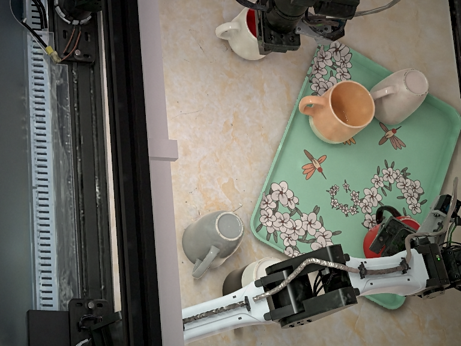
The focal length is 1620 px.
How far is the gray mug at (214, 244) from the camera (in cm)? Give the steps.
Actual size ≈ 8.0 cm
Edge pixels: (199, 219), (224, 260)
Size in pixels = sqrt((224 - 199)^2 + (260 - 219)^2) = 48 px
Distance = focal length * actual size / size in pixels = 1620 * 8.0 / 48 = 270.0 cm
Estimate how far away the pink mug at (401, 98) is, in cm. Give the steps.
Actual size ≈ 7.8 cm
Edge pixels: (386, 77), (412, 112)
Size in pixels = sqrt((412 - 386)^2 + (112 - 77)^2) = 44 px
Distance = focal length * actual size / size in pixels = 1620 * 7.8 / 44 = 287.2 cm
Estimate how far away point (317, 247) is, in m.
2.766
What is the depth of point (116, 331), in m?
2.410
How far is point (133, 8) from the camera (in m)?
1.681
